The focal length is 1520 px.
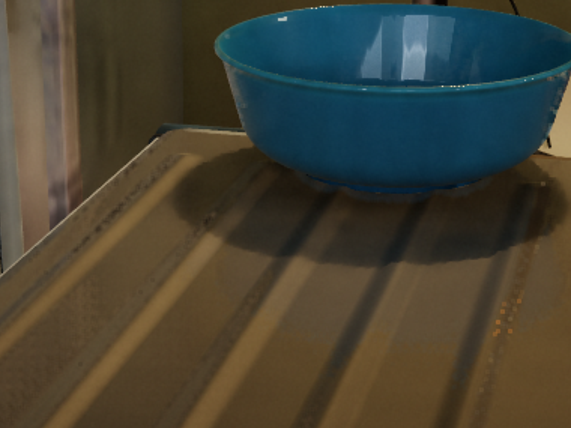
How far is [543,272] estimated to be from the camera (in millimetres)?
408

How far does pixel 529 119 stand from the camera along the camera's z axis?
454 millimetres

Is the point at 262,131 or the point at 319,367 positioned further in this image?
the point at 262,131

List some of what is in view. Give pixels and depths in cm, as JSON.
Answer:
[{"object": "blue bowl", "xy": [344, 108], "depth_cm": 43.8}]

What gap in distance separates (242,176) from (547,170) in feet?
0.32

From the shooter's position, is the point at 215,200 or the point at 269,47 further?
the point at 269,47

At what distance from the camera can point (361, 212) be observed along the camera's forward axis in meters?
0.45

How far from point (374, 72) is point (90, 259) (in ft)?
0.53

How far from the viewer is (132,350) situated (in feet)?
1.18

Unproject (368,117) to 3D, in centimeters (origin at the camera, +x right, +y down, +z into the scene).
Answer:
(2.4, -2.8, 43.8)

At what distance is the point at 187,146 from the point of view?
514 mm

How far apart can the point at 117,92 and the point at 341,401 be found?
2.14 metres

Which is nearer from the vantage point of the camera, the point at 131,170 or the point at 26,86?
the point at 131,170

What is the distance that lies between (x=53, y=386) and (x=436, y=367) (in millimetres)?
88

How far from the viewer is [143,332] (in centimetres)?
37.0

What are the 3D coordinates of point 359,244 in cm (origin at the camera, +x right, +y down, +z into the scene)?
(2.1, 0.8, 42.8)

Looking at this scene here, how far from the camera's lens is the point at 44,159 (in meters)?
2.22

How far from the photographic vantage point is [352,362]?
0.35 meters
